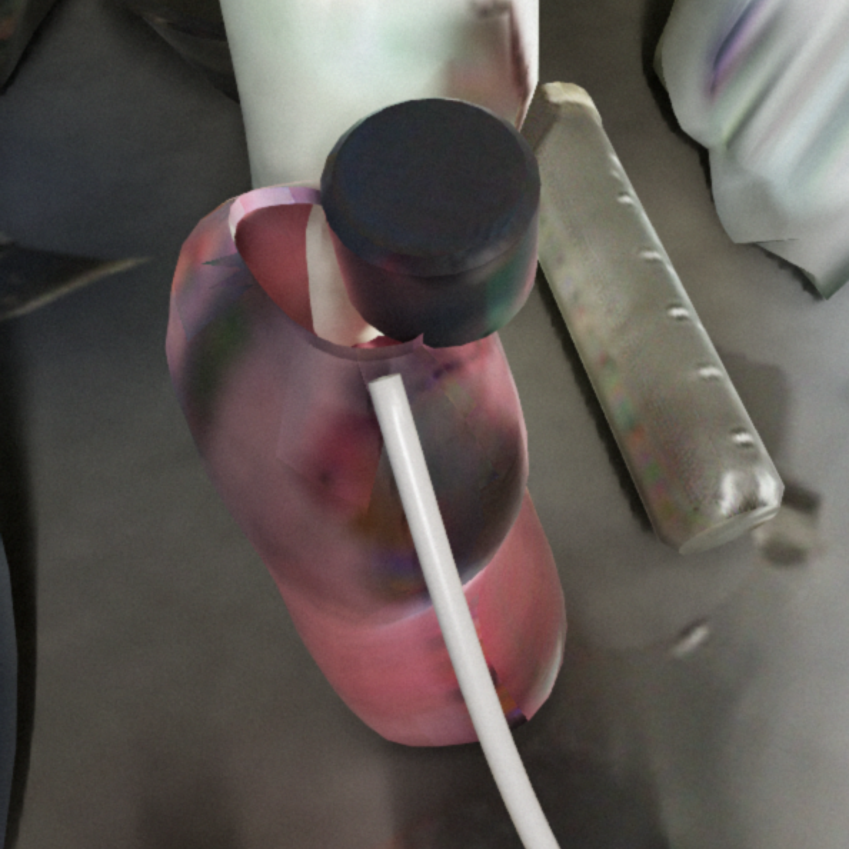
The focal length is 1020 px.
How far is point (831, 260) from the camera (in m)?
0.340
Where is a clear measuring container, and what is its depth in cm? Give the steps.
Pixel: (671, 363)
Edges: (574, 343), (683, 288)
Size in the image = sqrt((683 - 574)^2 + (343 - 288)^2) = 122 px
True size ≈ 3.8 cm
Distance from the camera = focal length * true size / size in the image = 1020 * 3.8 / 122 = 31.8 cm
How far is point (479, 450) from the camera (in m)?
0.163
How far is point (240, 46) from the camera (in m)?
0.198
